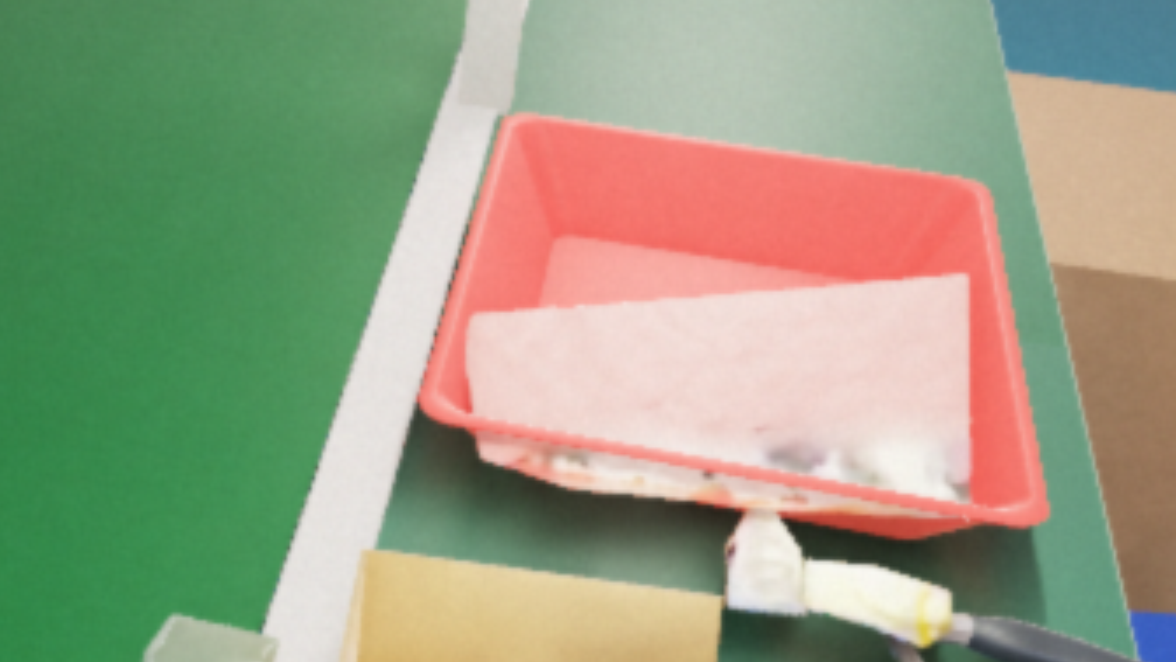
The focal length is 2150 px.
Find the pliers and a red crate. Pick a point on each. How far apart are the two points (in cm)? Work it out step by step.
Pliers: at (1034, 639), depth ≈ 107.1 cm
Red crate: at (768, 281), depth ≈ 144.8 cm
Gap in the image plane ≈ 21.7 cm
Depth gap = 144.8 − 107.1 = 37.7 cm
Straight-line distance = √(gap in the image plane² + depth gap²) = √(21.7² + 37.7²) = 43.5 cm
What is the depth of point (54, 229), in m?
1.453
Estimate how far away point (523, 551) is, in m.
1.162
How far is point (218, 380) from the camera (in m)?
1.295
